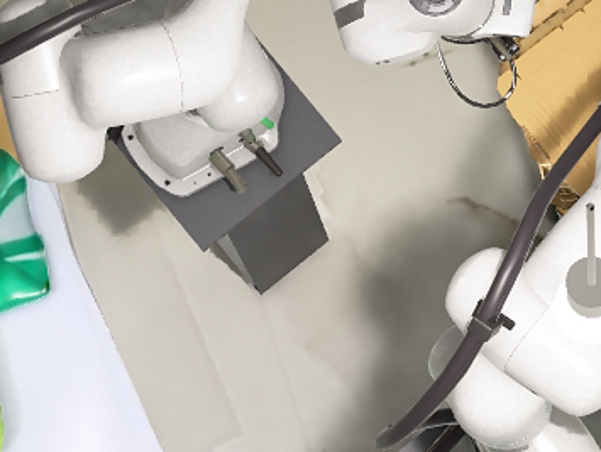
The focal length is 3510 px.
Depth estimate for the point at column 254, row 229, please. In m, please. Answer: 4.99 m
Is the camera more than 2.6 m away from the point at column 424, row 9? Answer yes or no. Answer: Yes
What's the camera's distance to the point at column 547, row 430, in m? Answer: 4.16 m
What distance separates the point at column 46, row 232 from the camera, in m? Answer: 5.24 m
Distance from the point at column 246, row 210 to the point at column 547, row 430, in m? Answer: 0.66 m
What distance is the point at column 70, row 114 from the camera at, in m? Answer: 4.03 m
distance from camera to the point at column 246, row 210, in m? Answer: 4.64 m
